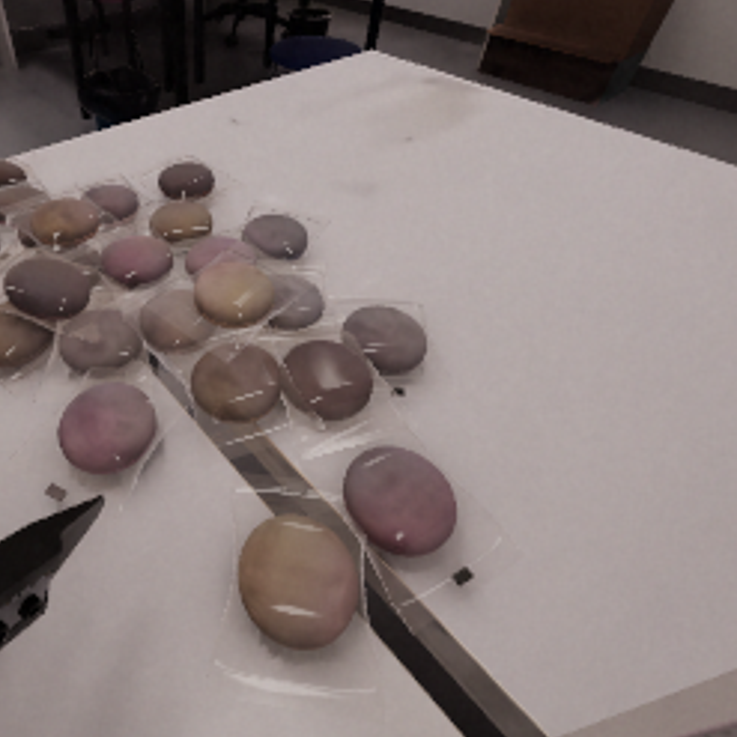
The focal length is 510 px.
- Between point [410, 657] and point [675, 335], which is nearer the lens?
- Point [675, 335]
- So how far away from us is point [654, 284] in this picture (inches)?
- 15.3 inches
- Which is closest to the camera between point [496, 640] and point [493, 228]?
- Point [496, 640]
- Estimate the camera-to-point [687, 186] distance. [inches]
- 19.3 inches
